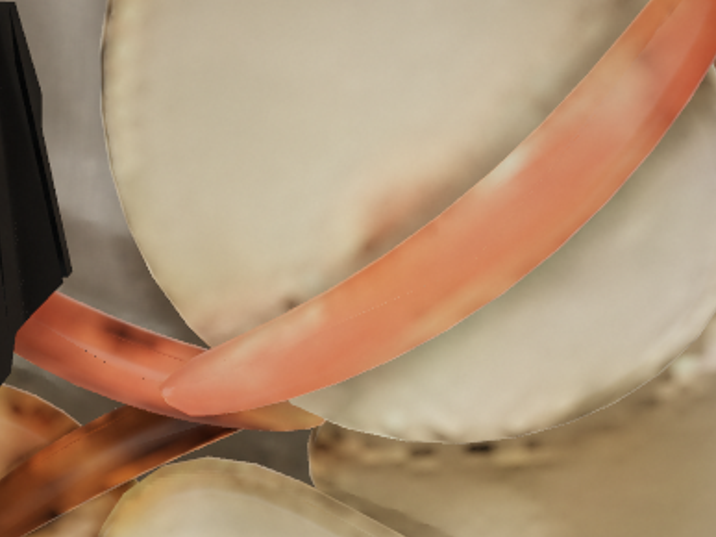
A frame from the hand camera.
The point at <472, 28> appears at a camera distance of 8.9 cm.
distance from the point at <326, 149> to the point at <617, 443> is roughly 3.5 cm
Of the point at <617, 443> and the point at <644, 97>, the one in front from the camera's view is the point at <644, 97>.
The point at <326, 149> is at a depth of 9.3 cm.
The camera is separated from the point at <518, 465> by 10.9 cm.
The camera sees the point at <692, 332> at a depth of 9.7 cm.
